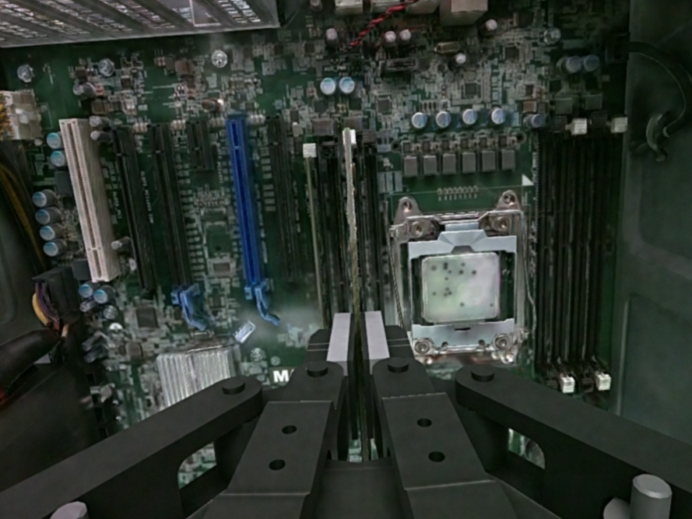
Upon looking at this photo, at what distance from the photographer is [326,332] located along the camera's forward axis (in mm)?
148

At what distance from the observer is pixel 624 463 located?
0.249 feet

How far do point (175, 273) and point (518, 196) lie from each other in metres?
0.192

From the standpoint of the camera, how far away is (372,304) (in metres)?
0.282

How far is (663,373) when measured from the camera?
245mm

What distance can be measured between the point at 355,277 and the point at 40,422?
0.608 feet

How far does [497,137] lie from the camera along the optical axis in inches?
10.14

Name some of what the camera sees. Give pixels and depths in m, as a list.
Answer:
- ram stick (320, 282): 0.245 m
- silver cpu chip (465, 301): 0.272 m

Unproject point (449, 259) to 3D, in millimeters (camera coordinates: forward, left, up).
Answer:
(266, -57, 0)

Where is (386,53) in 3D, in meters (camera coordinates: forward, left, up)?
(0.249, -0.021, 0.106)

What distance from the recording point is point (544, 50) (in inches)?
9.70

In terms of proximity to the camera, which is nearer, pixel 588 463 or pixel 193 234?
pixel 588 463

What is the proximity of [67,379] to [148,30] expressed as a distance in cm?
18.0

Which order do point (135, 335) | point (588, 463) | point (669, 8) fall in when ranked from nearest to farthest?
1. point (588, 463)
2. point (669, 8)
3. point (135, 335)

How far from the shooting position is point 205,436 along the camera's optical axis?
9.5 cm

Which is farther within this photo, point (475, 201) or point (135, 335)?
point (135, 335)

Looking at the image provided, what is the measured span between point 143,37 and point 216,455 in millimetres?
231

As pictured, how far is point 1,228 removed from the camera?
25.5cm
